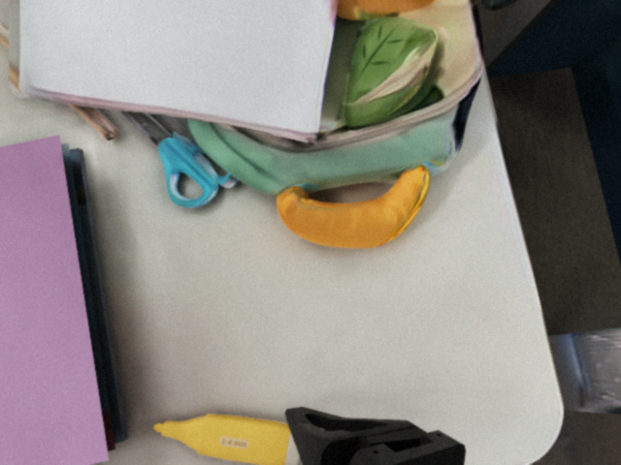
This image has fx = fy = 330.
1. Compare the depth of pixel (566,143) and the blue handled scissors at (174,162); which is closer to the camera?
the blue handled scissors at (174,162)
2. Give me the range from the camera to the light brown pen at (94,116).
about 0.245 metres
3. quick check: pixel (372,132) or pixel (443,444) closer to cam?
pixel (443,444)
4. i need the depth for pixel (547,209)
about 0.990 metres
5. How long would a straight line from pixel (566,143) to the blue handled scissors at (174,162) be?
about 1.215 metres
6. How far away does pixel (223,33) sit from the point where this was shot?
about 0.212 metres
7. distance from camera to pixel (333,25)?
about 0.210 metres
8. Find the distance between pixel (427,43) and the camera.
about 0.223 metres
